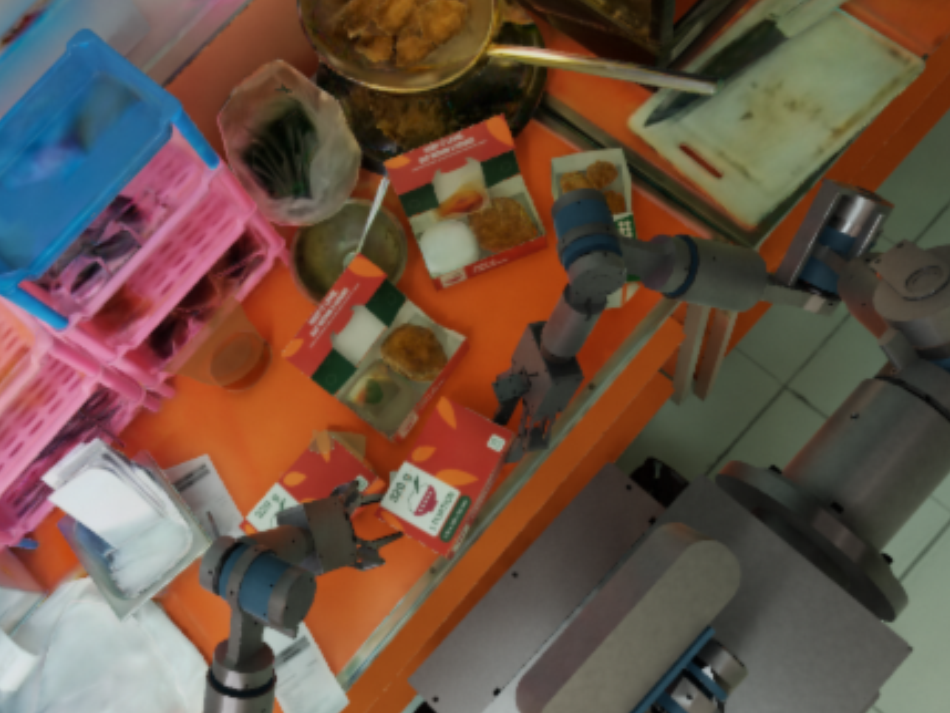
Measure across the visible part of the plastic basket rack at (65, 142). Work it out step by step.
Actual size ≈ 29.1 cm
Opposite edges: (29, 313), (202, 135)
Apparent size = sqrt((202 - 29)^2 + (313 - 135)^2) = 248 px
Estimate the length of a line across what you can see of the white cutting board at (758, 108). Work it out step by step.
Actual size ≈ 34.5 cm
Opposite edges: (686, 176), (856, 19)
Apparent size = sqrt((856 - 686)^2 + (176 - 19)^2) = 231 px
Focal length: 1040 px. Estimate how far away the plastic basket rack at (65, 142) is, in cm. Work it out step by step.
Distance = focal length * actual size / apparent size = 1040 * 29.1 / 248 = 122.0 cm
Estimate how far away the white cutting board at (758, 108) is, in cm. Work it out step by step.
Distance = focal length * actual size / apparent size = 1040 * 34.5 / 231 = 155.3 cm
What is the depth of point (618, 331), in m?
1.463
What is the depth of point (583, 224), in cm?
105.4
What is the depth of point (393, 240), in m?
1.554
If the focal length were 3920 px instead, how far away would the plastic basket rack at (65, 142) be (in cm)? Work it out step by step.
Distance = focal length * actual size / apparent size = 3920 * 29.1 / 248 = 460.0 cm
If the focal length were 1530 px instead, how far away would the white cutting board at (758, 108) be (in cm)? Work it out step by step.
Distance = focal length * actual size / apparent size = 1530 * 34.5 / 231 = 228.5 cm
